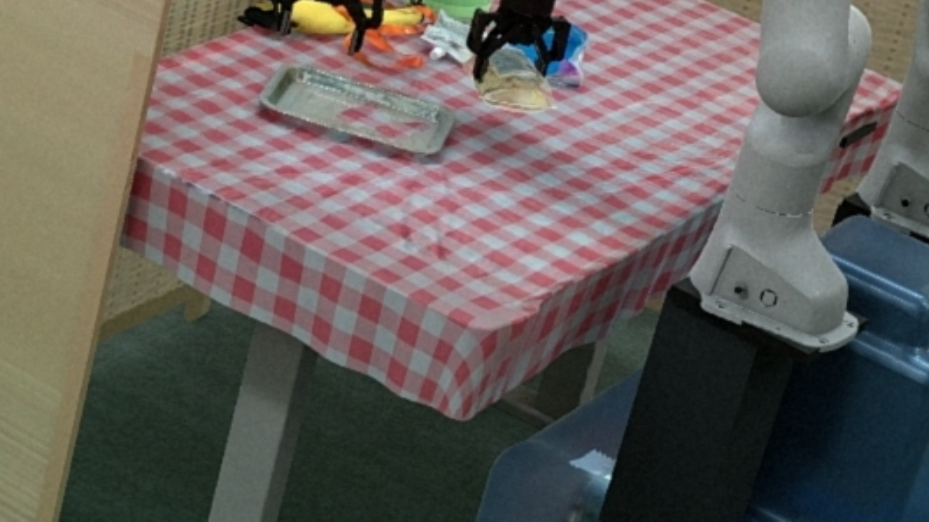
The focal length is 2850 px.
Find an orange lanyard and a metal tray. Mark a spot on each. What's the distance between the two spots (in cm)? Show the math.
Orange lanyard: pixel (393, 28), depth ~ 421.9 cm
Metal tray: pixel (297, 104), depth ~ 389.2 cm
Difference across the image ~ 17.0 cm
Depth difference = 421.9 - 389.2 = 32.7 cm
Distance = sqrt(difference across the image**2 + depth difference**2) = sqrt(17.0**2 + 32.7**2) = 36.9 cm
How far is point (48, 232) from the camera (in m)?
3.688
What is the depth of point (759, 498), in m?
3.869
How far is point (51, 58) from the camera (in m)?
3.616
